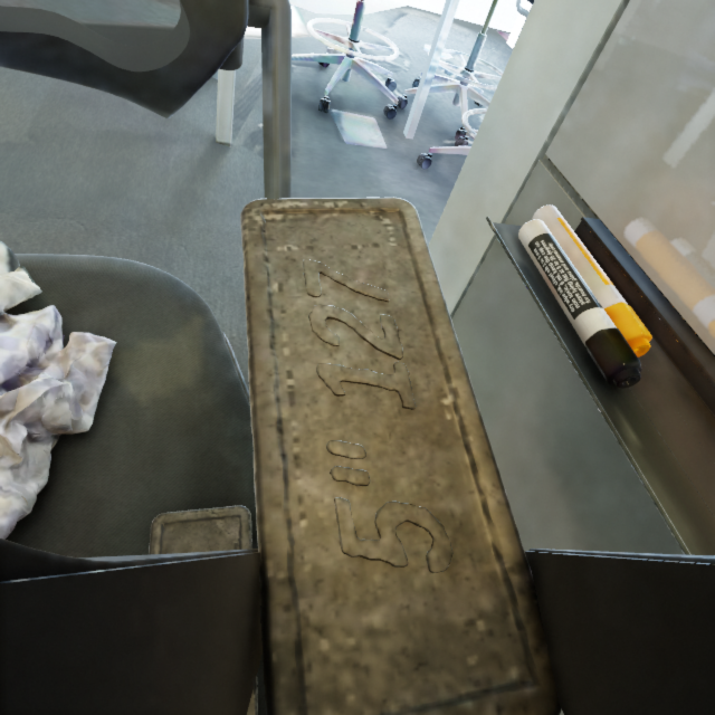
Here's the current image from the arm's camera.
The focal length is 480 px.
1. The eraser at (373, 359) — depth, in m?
0.112 meters
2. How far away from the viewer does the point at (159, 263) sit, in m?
1.489 meters
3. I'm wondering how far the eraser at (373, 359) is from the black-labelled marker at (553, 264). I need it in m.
0.197 meters
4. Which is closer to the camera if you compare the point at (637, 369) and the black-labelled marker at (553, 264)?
The point at (637, 369)
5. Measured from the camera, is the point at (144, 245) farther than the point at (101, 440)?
Yes
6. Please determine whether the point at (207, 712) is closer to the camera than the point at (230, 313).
Yes
